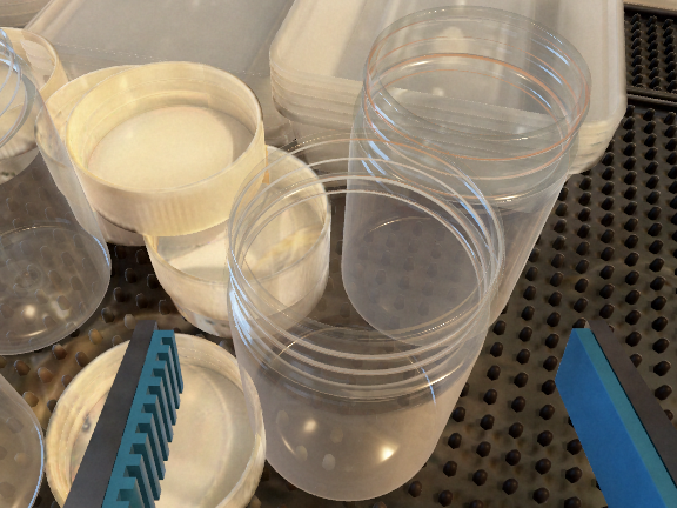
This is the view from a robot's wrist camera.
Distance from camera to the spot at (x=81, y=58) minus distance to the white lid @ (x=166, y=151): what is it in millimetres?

43 mm

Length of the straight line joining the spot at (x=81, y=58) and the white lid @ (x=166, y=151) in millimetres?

80 mm

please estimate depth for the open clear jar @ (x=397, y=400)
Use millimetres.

125 mm

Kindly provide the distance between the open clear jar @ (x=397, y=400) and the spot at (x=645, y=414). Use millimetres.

44 mm

